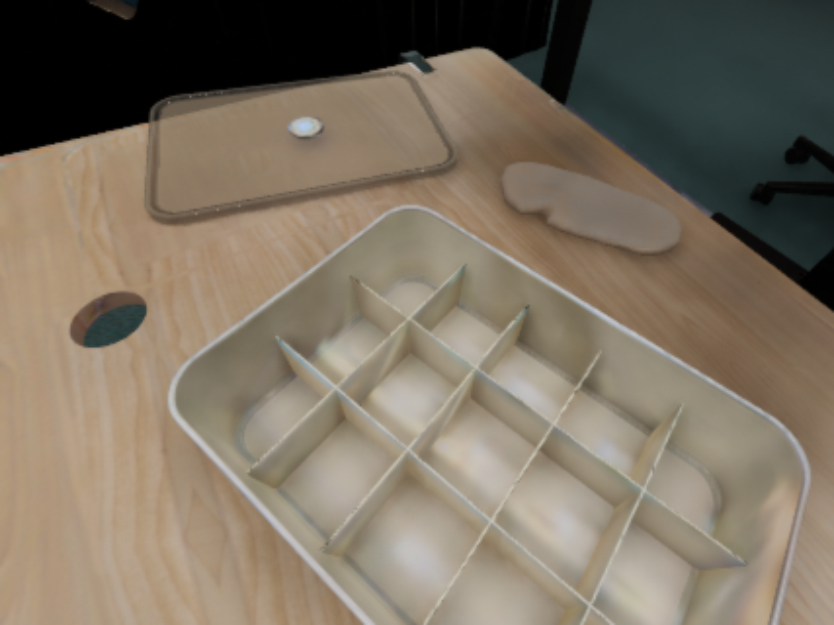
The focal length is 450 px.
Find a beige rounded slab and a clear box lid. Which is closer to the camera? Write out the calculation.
Beige rounded slab: at (625, 211), depth ≈ 44.9 cm
Clear box lid: at (395, 122), depth ≈ 52.1 cm
Comparison: 44.9 < 52.1
Closer to the camera: beige rounded slab
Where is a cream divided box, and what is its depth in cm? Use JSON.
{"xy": [512, 510], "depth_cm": 27.7}
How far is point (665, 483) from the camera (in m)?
0.294
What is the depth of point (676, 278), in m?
0.413
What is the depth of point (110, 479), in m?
0.274
